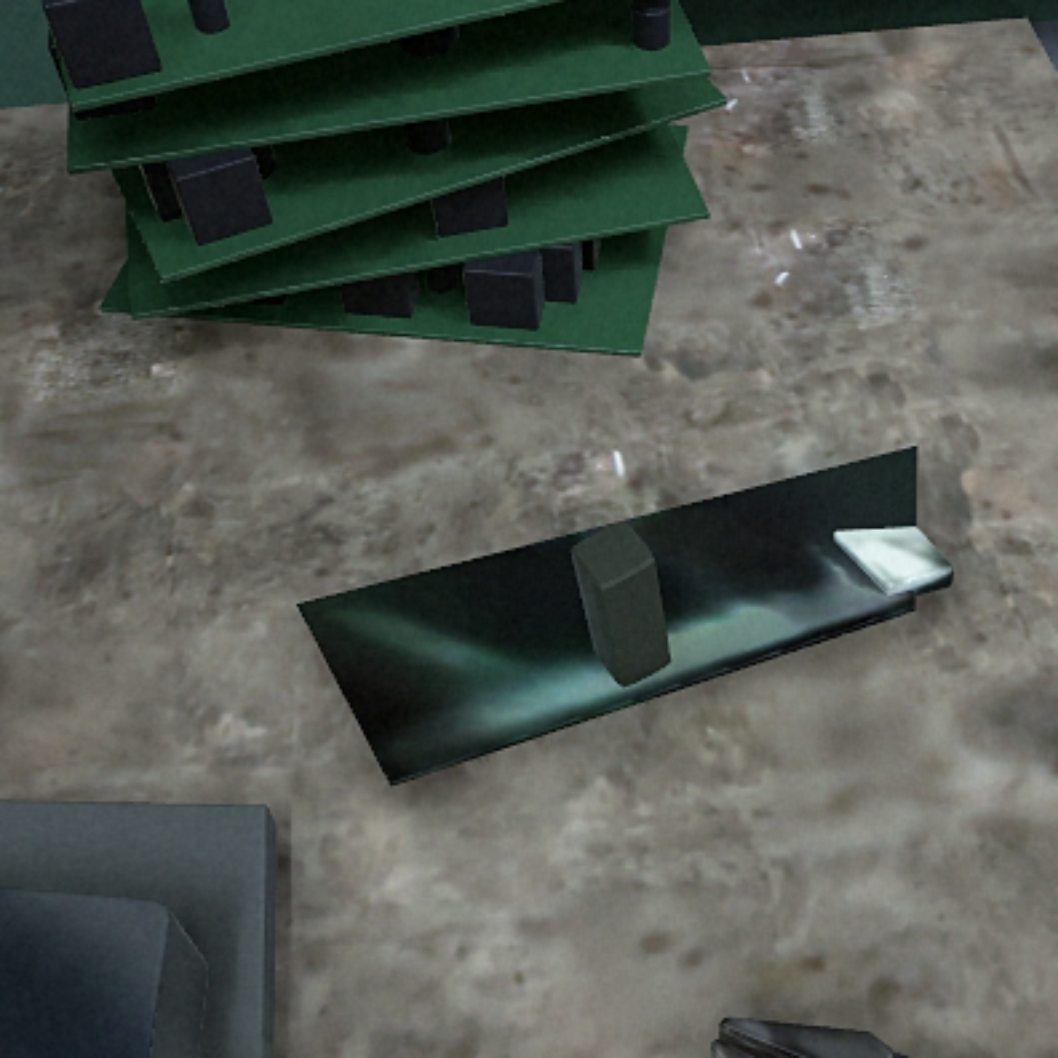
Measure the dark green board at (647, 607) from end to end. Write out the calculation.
Real span ≈ 14.2 cm
Endpoints: (344, 695), (918, 529)
Apparent span = sqrt((918 - 344)^2 + (695 - 529)^2) = 598 px
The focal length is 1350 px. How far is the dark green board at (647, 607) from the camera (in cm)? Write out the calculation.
Distance = focal length * real span / apparent span = 1350 * 14.2 / 598 = 32.1 cm
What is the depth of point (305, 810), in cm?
29.7
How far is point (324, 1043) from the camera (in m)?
0.266
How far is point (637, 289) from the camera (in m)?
0.394
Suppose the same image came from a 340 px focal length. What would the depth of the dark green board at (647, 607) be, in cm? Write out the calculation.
Distance = focal length * real span / apparent span = 340 * 14.2 / 598 = 8.1 cm
